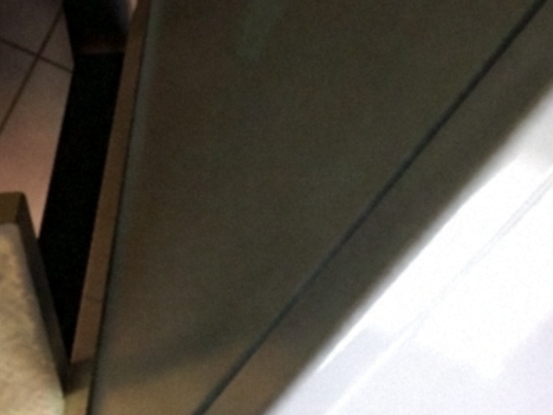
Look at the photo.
the oven door located at <79, 380> range from camera: 23.7 inches
which farther the surface at <117, 211> or the surface at <288, 397>: the surface at <117, 211>
straight-line distance the oven door located at <79, 380> to the surface at <117, 211>: 5.4 inches
the surface at <462, 328>–the surface at <135, 28> distance: 25.3 inches
the surface at <327, 336> camera depth: 13.3 inches
distance camera to the surface at <462, 328>: 13.3 inches
distance from the surface at <327, 336> to the surface at <288, 397>: 1.2 inches
